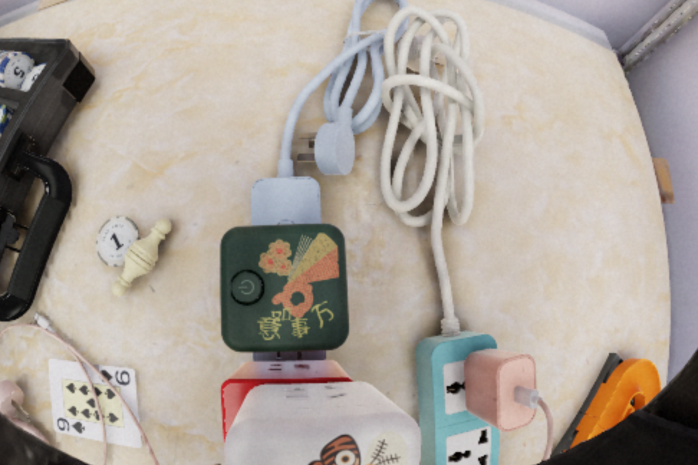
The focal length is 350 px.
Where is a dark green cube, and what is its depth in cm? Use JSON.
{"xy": [292, 294], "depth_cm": 15.0}
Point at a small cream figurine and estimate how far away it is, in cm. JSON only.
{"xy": [144, 261], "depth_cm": 22.0}
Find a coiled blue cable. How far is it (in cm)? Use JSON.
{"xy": [333, 148], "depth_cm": 21.5}
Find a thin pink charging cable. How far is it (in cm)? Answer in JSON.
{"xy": [46, 323], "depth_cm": 22.5}
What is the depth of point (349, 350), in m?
0.231
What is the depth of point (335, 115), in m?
0.243
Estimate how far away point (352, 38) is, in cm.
24.5
